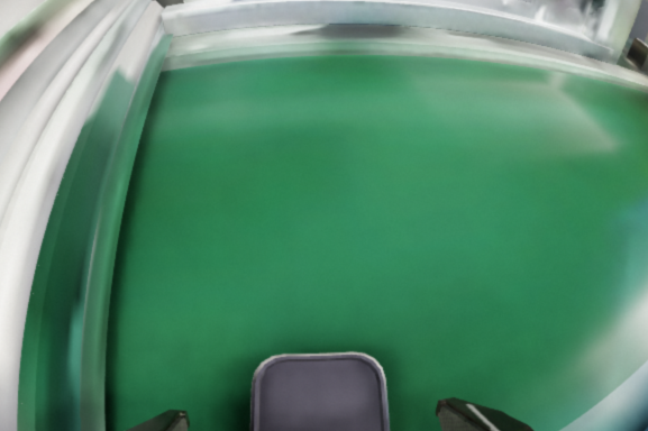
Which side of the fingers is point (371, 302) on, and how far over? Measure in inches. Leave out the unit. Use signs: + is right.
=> +0.9
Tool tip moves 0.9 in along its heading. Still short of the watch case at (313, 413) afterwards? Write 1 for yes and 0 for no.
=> 0
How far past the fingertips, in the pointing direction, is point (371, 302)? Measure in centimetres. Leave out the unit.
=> 4.5
